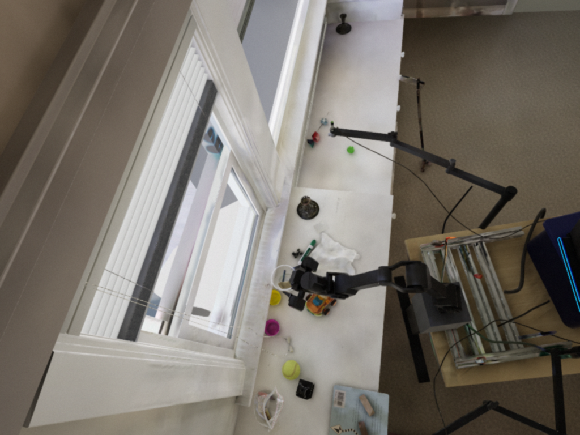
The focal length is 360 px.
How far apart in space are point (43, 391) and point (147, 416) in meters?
0.332

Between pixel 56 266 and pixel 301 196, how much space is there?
1177 millimetres

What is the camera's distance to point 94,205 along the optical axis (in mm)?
485

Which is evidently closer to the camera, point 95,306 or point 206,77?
point 95,306

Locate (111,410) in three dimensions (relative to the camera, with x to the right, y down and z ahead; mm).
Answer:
(-271, 294, 554)

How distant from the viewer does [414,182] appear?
8.738 feet

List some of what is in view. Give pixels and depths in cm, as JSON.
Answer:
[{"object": "dark metal candle holder", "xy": [308, 206], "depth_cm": 148.5}]

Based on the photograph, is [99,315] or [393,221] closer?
[99,315]

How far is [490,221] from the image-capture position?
4.957 feet

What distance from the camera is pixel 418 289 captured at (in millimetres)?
973

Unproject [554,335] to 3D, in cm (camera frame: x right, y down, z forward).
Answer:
(101.3, 45.0, 139.4)

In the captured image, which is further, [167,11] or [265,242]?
[265,242]

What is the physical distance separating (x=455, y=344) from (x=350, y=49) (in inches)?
65.68

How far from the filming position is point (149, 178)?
0.658m

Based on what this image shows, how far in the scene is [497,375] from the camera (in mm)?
1376

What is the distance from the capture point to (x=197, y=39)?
2.441 ft

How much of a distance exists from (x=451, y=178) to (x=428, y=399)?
1.478 metres

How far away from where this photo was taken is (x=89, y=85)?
1.457 ft
